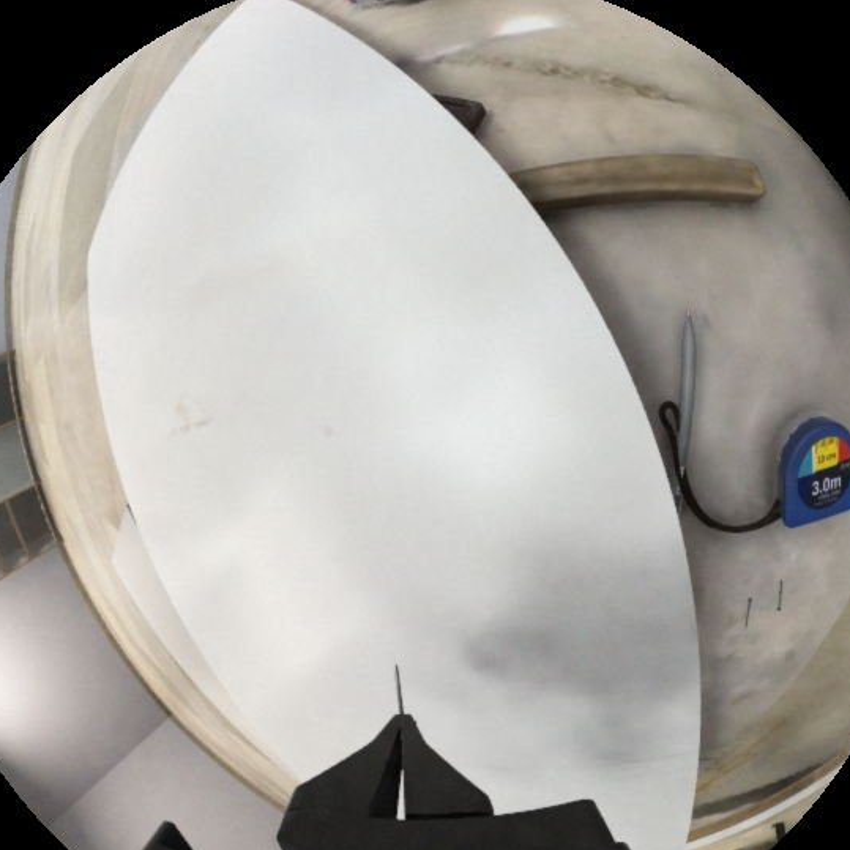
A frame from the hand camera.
> Need depth of the large white board at (x=431, y=521) from the camera. Answer in a sentence.
The camera sees the large white board at (x=431, y=521) at a depth of 0.144 meters.
> Need depth of the grey pencil at (x=688, y=331) from the camera. Answer in a sentence.
The camera sees the grey pencil at (x=688, y=331) at a depth of 0.136 meters.
> Sideways, where's the grey pencil at (x=688, y=331) compared to the fingertips? Answer in a sentence.
To line the gripper up with the grey pencil at (x=688, y=331), it needs to move 0.147 meters right.
> Vertical misalignment, gripper frame, to the large white board at (x=431, y=521): how much and which way? Answer in a sentence.
Seen from the wrist camera, the large white board at (x=431, y=521) sits off the gripper axis vertically, at 0.087 meters up.
> Exercise: find the lateral displacement from the fingertips to the large white board at (x=431, y=521). Answer in a sentence.
Relative to the jaws, the side-to-side position of the large white board at (x=431, y=521) is 0.012 meters right.
> The grey pencil at (x=688, y=331) - up or down from the tool axis in the wrist image? Answer in a sentence.
To aim directly at the grey pencil at (x=688, y=331), the end effector must shift, in its own camera frame, up.
